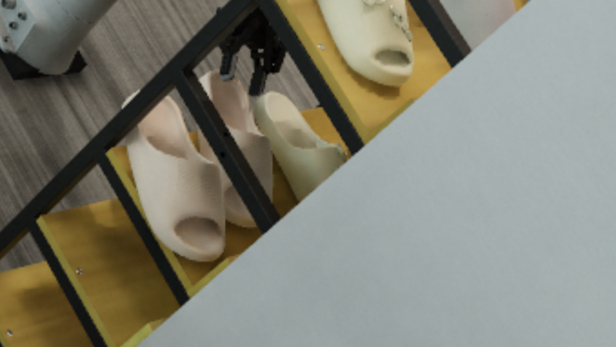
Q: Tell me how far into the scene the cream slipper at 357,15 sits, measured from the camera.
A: 1.99 m
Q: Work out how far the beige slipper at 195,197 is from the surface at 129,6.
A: 1.17 m
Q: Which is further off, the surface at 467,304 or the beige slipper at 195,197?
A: The beige slipper at 195,197
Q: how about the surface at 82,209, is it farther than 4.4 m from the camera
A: No
